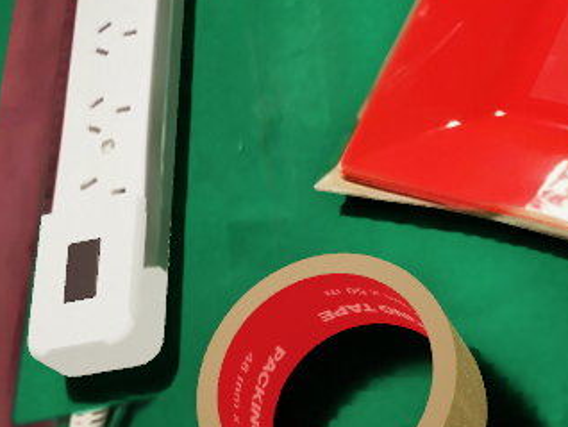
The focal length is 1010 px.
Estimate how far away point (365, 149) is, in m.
0.40
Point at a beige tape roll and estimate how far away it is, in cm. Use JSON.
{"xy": [456, 410], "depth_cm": 32.4}
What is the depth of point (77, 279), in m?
0.40
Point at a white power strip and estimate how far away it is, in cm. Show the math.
Position in the image: (91, 211)
Edges: (46, 178), (173, 185)
Span in the image = √((173 - 46)² + (185 - 178)²) = 127 px
True span ≈ 5.2 cm
Depth = focal length · true span / span in the image = 1010 · 5.2 / 127 = 41.4 cm
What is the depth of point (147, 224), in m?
0.41
